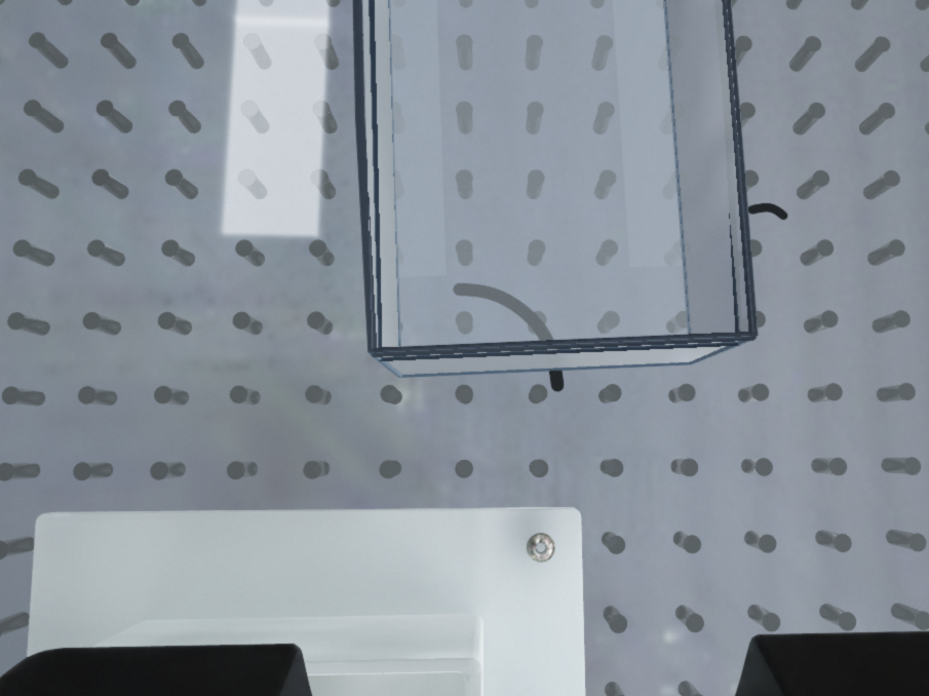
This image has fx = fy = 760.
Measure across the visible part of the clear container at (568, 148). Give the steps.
Actual span: about 10.5 cm
Edges: (355, 106), (737, 85)
Span in the image = sqrt((737 - 355)^2 + (106 - 85)^2) = 383 px
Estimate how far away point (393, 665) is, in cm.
18.8
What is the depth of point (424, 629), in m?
0.220
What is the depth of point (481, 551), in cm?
24.2
